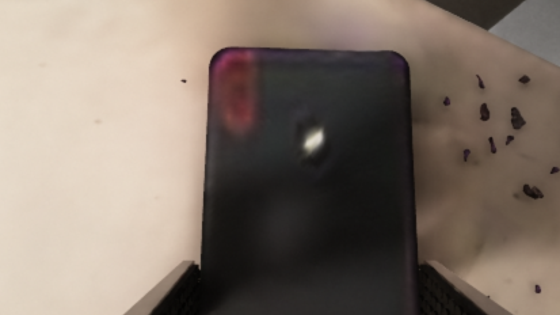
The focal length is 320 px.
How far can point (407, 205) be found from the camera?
0.12 m

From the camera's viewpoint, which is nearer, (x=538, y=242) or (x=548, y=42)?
(x=538, y=242)

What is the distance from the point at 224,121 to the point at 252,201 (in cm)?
3.3

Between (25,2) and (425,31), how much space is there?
0.19 meters

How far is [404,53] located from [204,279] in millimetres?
133

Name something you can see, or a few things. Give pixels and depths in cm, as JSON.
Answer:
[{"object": "black rounded rectangular panel", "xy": [303, 190], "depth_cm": 12.4}]

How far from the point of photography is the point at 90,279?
0.14 m

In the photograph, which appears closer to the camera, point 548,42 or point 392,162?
point 392,162

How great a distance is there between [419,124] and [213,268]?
109mm

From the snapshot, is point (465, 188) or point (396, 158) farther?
point (465, 188)

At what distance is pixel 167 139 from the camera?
15.0 cm

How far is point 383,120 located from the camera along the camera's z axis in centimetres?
12.6

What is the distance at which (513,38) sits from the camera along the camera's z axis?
1.822 ft

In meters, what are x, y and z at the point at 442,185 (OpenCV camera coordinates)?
(0.074, 0.013, 0.145)

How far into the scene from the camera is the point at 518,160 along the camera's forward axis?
0.15 metres

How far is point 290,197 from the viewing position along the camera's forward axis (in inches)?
4.87

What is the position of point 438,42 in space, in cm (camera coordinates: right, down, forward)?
(7.6, -5.5, 15.3)

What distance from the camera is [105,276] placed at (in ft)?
0.47
